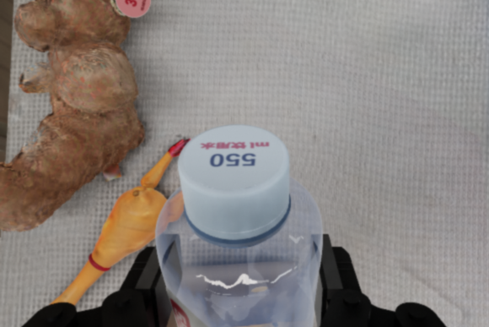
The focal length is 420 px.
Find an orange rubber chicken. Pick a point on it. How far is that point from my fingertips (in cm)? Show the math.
Where the fingertips would meet: pixel (245, 257), depth ≈ 16.9 cm
Orange rubber chicken: pixel (135, 221), depth ≈ 53.4 cm
Forward = object depth - fingertip depth = 53.4 - 16.9 = 36.5 cm
Right of the fingertips ≈ -16.2 cm
Down from the fingertips ≈ 3.5 cm
Straight-line distance = √(forward² + right² + down²) = √(36.5² + (-16.2)² + 3.5²) = 40.1 cm
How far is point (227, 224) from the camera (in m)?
0.116
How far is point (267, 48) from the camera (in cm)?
62.2
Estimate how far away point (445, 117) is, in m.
0.613
